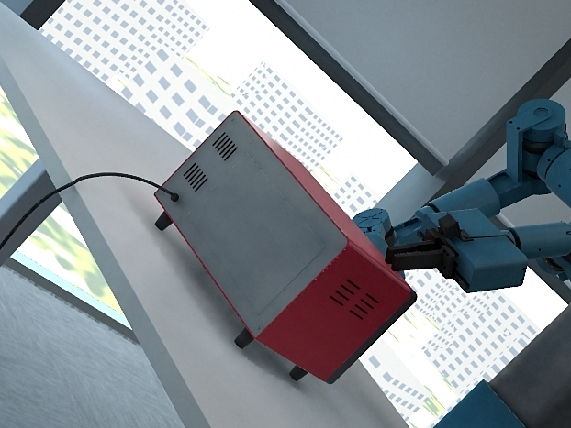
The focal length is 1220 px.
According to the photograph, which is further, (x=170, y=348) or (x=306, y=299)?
(x=306, y=299)

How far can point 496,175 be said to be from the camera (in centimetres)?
244.3

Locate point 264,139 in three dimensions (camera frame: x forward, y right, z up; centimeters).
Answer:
(167.8, -2.8, 10.2)

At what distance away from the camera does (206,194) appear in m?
1.685

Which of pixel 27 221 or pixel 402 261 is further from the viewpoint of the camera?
pixel 27 221

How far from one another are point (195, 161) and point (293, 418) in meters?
0.428

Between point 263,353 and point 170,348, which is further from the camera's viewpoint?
point 263,353

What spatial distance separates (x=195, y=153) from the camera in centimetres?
173.5

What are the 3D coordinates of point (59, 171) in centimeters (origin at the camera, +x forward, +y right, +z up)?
(160.1, -29.8, 5.6)

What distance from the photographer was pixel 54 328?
3.383 metres

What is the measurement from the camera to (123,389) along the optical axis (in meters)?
3.419

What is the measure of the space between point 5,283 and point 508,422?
67.04 inches

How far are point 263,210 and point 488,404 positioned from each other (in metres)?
0.763

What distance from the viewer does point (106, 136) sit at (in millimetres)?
1985

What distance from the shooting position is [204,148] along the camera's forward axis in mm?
1730

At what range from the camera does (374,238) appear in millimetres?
2227

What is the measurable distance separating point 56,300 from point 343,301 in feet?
7.111

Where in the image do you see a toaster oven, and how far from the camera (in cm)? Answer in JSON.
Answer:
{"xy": [263, 197], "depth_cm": 161.9}
